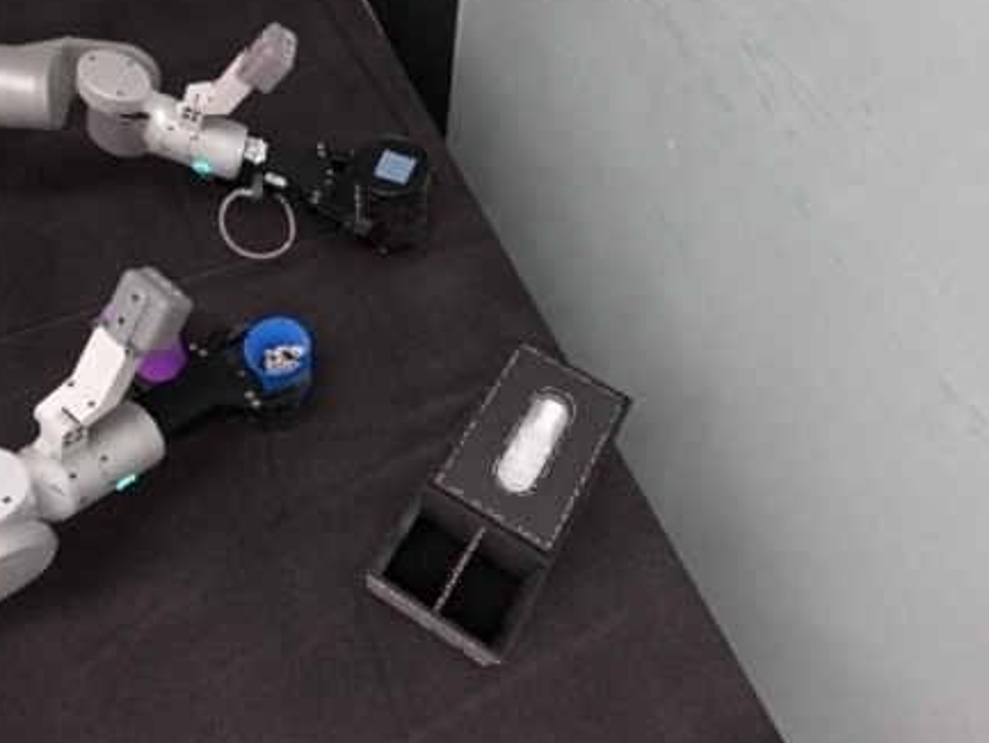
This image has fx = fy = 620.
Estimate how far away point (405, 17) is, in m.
1.28
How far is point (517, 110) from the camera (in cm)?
117.5
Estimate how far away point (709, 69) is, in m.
0.71
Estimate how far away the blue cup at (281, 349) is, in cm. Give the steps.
True size ≈ 6.2 cm
Edge pixels: (249, 365), (308, 336)
Apparent size = √((308 - 249)² + (365 - 336)²) = 66 px
Distance from the camera = focal length · true size / apparent size = 620 · 6.2 / 66 = 58.2 cm
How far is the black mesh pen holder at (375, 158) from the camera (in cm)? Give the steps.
True size ≈ 13.1 cm
Edge pixels: (391, 134), (391, 253)
Apparent size = 253 - 134 = 119 px
Distance from the camera = focal length · true size / apparent size = 620 · 13.1 / 119 = 68.3 cm
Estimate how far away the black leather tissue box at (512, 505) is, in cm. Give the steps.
True size ≈ 12.7 cm
Edge pixels: (434, 462), (566, 535)
Apparent size = √((566 - 434)² + (535 - 462)²) = 151 px
Distance from the camera = focal length · true size / apparent size = 620 · 12.7 / 151 = 52.1 cm
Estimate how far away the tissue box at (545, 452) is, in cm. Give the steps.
True size ≈ 11.5 cm
Edge pixels: (475, 410), (586, 477)
Apparent size = √((586 - 475)² + (477 - 410)²) = 130 px
Distance from the camera = focal length · true size / apparent size = 620 · 11.5 / 130 = 54.8 cm
